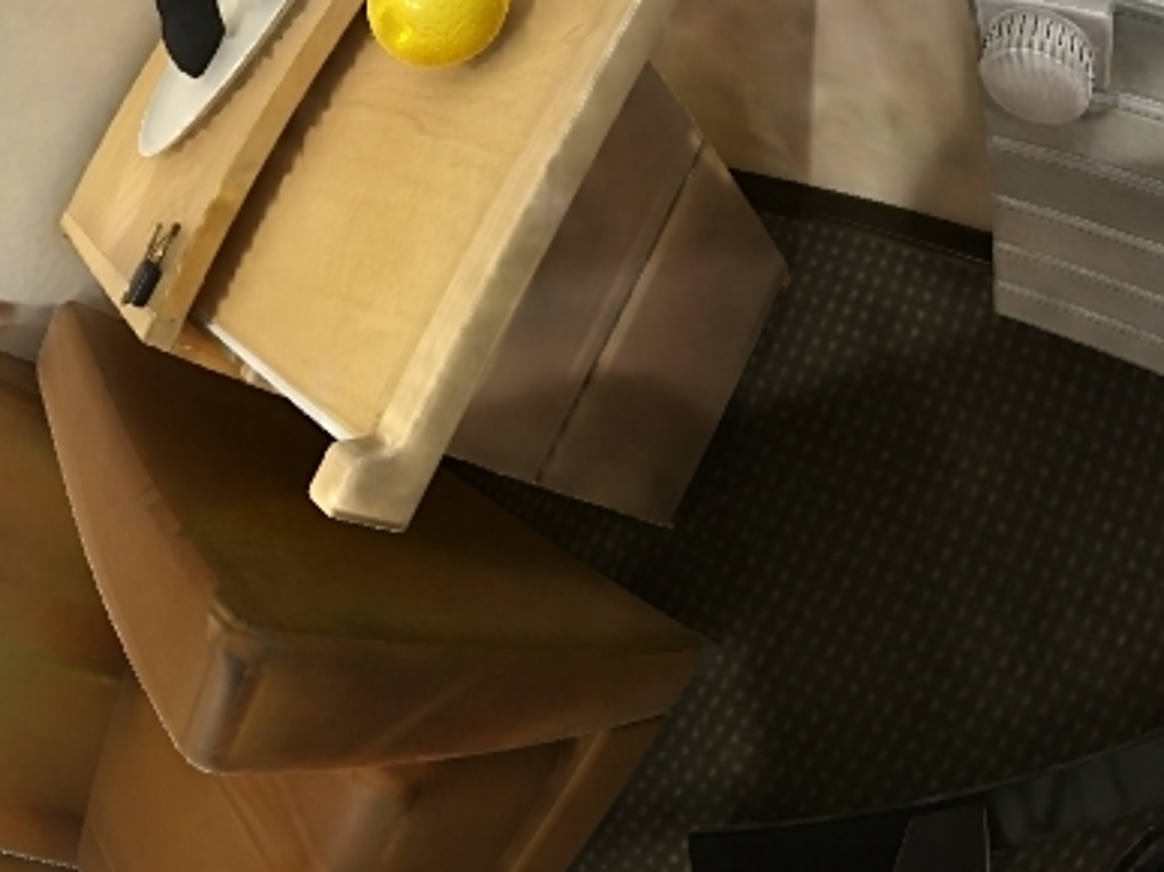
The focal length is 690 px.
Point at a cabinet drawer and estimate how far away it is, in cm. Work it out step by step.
Location: (636, 446)
Edges: (600, 504), (748, 203)
Span in pixels = sqrt((748 - 600)**2 + (504 - 203)**2) = 335 px
Actual span ~ 37.7 cm
Depth = focal length * actual span / span in pixels = 690 * 37.7 / 335 = 77.7 cm
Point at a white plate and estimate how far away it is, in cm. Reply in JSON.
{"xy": [163, 112], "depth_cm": 50.4}
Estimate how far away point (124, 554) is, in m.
0.366
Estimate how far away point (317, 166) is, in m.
0.372
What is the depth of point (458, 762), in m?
0.482
